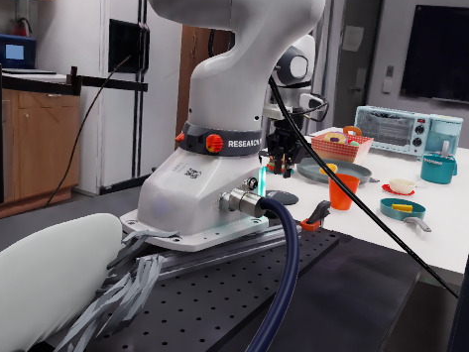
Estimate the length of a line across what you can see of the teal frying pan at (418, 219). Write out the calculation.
Physical size ≈ 11.8 cm
Edges: (379, 201), (423, 218)
Apparent size = sqrt((423 - 379)^2 + (218 - 201)^2) = 47 px
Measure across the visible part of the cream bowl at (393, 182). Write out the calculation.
Physical size ≈ 7.4 cm
Edges: (389, 185), (415, 185)
Apparent size = 415 - 389 = 26 px
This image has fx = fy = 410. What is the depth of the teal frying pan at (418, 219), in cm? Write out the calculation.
Distance = focal length * physical size / apparent size = 410 * 11.8 / 47 = 102.9 cm
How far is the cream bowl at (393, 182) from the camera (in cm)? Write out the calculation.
Distance = focal length * physical size / apparent size = 410 * 7.4 / 26 = 116.7 cm
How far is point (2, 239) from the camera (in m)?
0.592
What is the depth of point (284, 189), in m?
1.153
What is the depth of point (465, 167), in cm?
183.7
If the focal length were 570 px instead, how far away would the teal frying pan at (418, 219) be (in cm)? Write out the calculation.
Distance = focal length * physical size / apparent size = 570 * 11.8 / 47 = 143.1 cm
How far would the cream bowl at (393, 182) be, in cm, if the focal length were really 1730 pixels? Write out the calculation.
Distance = focal length * physical size / apparent size = 1730 * 7.4 / 26 = 492.4 cm
